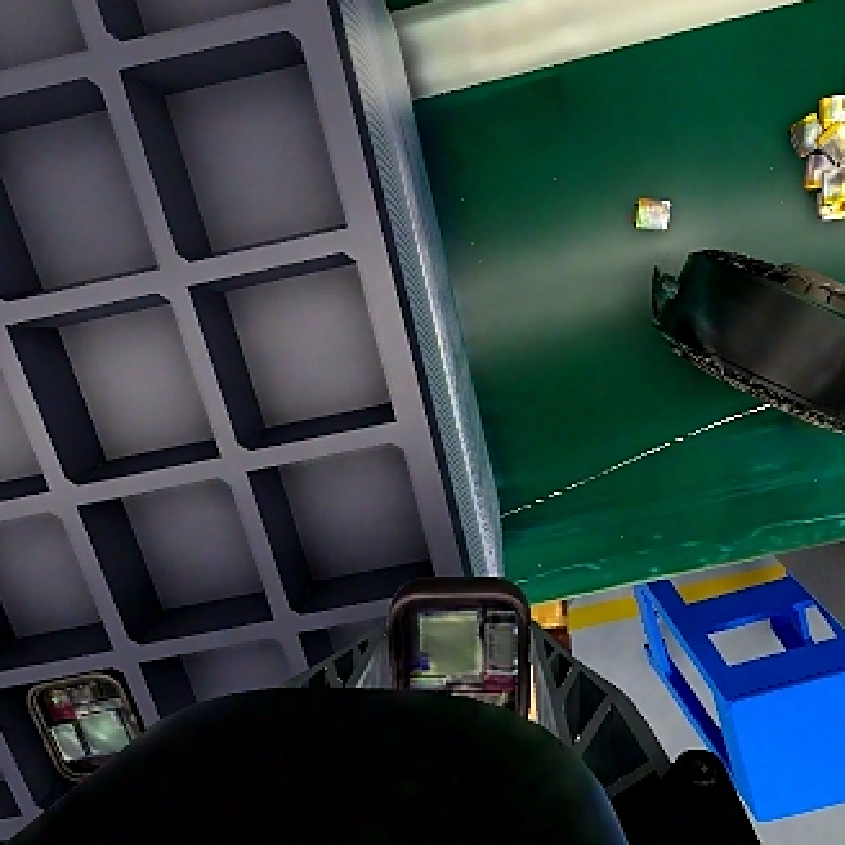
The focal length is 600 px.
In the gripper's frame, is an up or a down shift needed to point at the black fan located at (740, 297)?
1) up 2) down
1
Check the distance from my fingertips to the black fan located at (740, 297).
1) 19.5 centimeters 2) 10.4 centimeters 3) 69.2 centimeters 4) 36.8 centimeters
1
